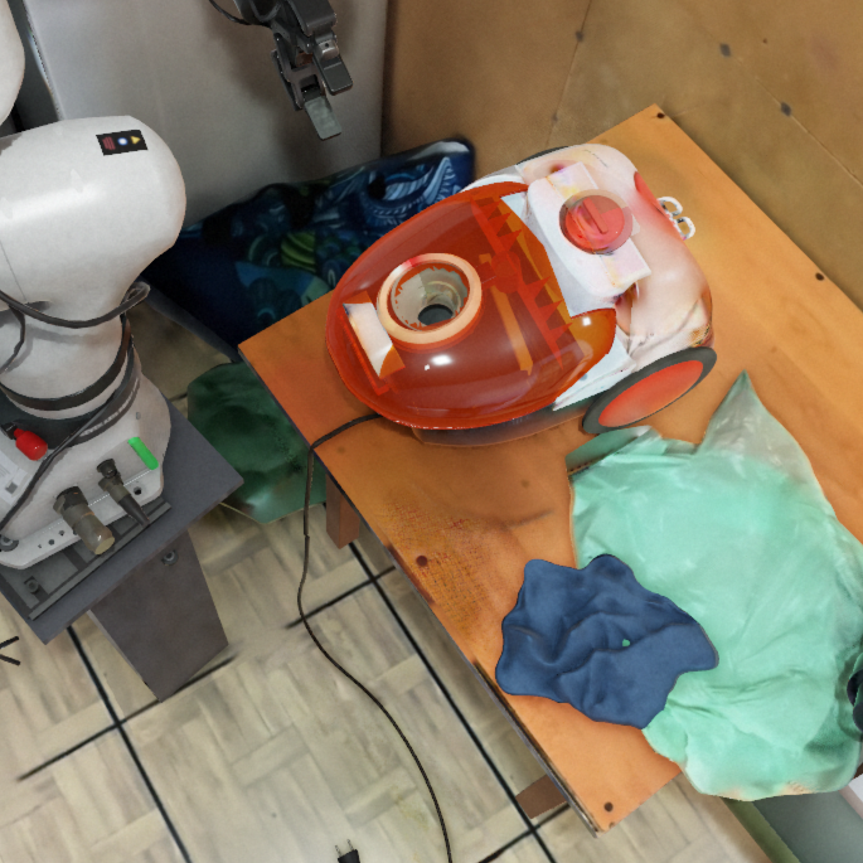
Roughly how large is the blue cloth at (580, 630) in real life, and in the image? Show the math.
True size ≈ 18.0 cm
Endpoints: (512, 609), (705, 670)
Size in pixels = √((705 - 512)² + (670 - 609)²) = 202 px
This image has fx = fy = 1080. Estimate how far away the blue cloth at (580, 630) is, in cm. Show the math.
Distance = focal length × true size / size in pixels = 1080 × 18.0 / 202 = 96.2 cm
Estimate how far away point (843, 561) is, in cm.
102.7
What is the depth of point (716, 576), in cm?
102.6
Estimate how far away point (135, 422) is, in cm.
95.7
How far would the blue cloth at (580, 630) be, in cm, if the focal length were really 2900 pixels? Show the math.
Distance = focal length × true size / size in pixels = 2900 × 18.0 / 202 = 258.4 cm
